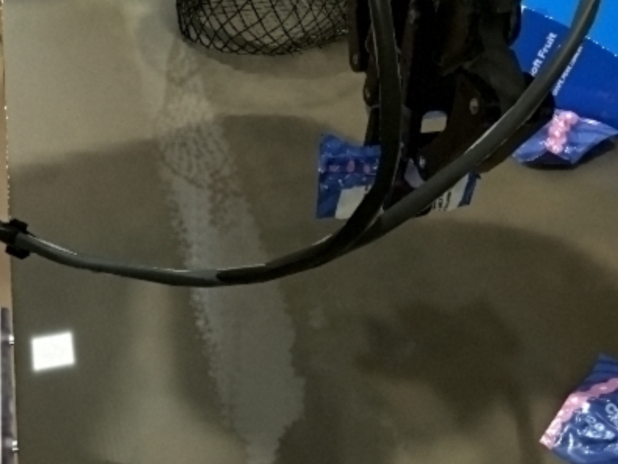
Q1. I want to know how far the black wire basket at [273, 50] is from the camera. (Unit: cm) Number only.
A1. 53.4

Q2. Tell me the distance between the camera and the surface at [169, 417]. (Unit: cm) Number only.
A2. 32.9

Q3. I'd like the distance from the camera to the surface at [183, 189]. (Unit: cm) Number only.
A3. 43.2

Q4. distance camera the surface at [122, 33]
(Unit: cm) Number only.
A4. 54.4

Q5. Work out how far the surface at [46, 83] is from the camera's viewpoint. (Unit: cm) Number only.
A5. 49.1

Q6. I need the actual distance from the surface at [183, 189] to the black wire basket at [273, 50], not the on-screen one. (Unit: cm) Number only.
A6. 15.3

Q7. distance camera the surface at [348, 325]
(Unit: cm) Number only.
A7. 37.5

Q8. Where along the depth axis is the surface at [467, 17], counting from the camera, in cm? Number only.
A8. 25.7

